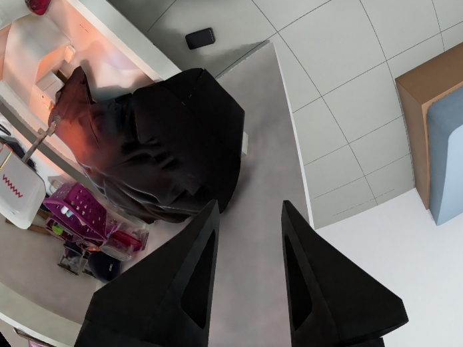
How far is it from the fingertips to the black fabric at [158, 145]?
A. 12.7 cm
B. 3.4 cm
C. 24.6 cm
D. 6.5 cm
C.
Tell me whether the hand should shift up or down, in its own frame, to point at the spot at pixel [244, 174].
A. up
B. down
B.
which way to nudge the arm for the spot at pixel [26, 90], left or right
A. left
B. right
A.
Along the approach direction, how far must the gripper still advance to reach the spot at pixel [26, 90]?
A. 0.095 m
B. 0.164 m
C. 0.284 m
B.
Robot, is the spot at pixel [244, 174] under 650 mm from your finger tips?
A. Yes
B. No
A.
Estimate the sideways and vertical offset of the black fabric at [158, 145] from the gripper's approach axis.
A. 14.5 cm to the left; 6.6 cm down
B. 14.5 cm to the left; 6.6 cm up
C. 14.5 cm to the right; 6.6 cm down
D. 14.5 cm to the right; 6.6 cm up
A.
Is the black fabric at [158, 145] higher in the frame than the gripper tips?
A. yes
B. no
A.
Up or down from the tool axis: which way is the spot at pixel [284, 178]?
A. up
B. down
B.
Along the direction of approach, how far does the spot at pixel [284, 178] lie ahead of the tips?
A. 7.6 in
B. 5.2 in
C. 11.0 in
A.
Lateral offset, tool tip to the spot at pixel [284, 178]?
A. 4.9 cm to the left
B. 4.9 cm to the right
B.
